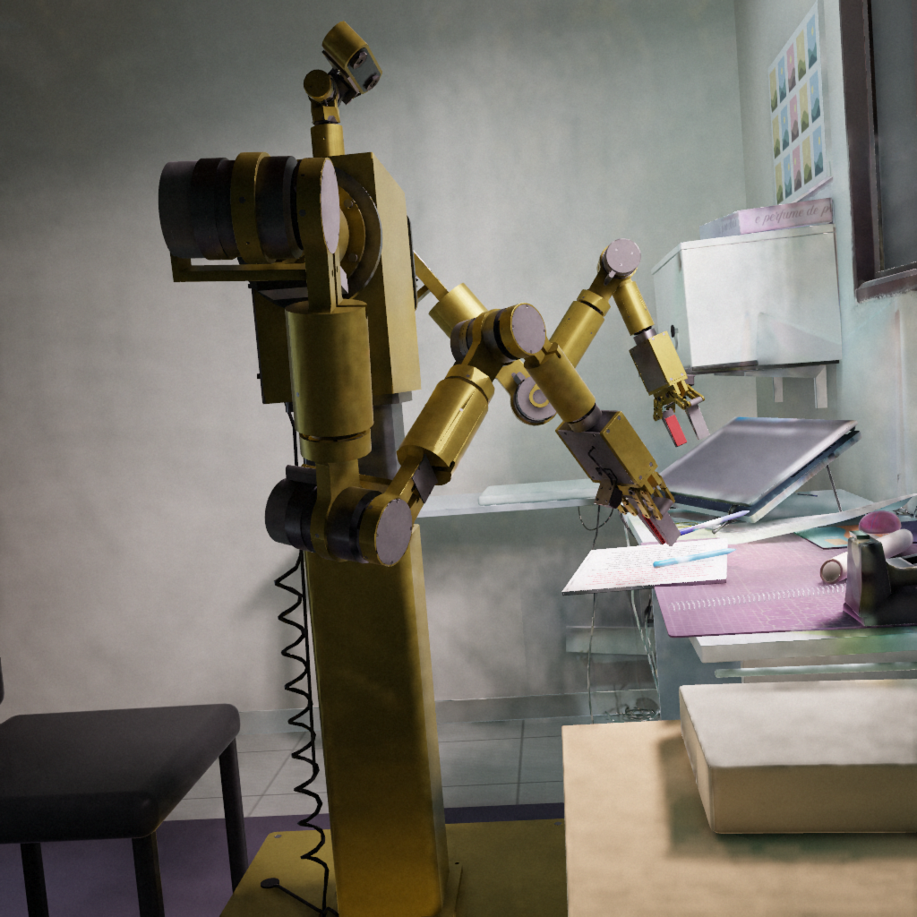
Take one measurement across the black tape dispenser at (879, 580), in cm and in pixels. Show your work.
Actual span ≈ 8.4 cm
Edge pixels: (879, 542), (879, 624)
Span in pixels = 624 − 542 = 82 px
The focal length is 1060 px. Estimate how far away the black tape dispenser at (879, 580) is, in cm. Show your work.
Depth = focal length × actual span ÷ span in pixels = 1060 × 8.4 ÷ 82 = 108.6 cm
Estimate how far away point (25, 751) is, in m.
1.68
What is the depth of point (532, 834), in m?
1.68
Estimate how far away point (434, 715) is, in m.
1.52
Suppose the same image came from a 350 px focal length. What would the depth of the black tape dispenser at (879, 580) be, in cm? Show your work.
Depth = focal length × actual span ÷ span in pixels = 350 × 8.4 ÷ 82 = 35.9 cm
